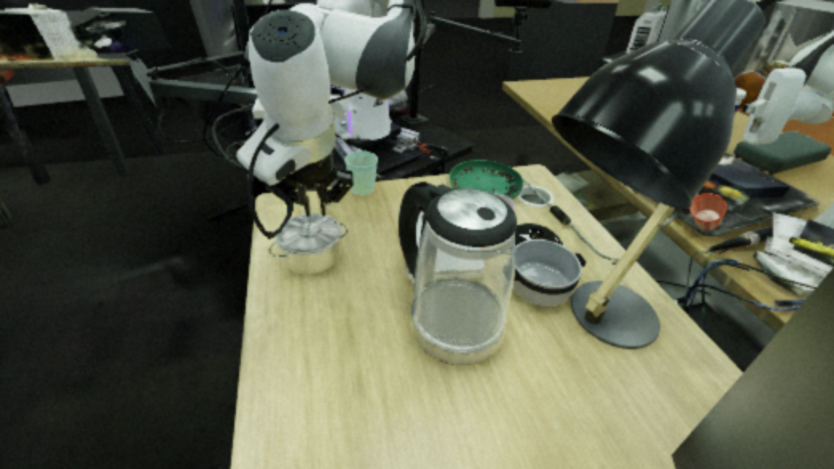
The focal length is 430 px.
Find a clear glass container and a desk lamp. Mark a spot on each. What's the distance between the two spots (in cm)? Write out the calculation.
Clear glass container: pixel (471, 331), depth: about 61.6 cm
Desk lamp: pixel (659, 98), depth: about 33.8 cm
Offset across the image: about 29.5 cm
Depth offset = 61.6 - 33.8 = 27.8 cm
Total distance = sqrt(offset across the image^2 + depth offset^2) = sqrt(29.5^2 + 27.8^2) = 40.5 cm
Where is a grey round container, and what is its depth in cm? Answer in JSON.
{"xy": [558, 275], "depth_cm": 82.7}
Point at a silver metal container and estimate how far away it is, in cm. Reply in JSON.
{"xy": [300, 260], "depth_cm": 77.6}
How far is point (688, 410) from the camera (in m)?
0.617
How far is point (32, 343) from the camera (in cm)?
155.7
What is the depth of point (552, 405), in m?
0.613
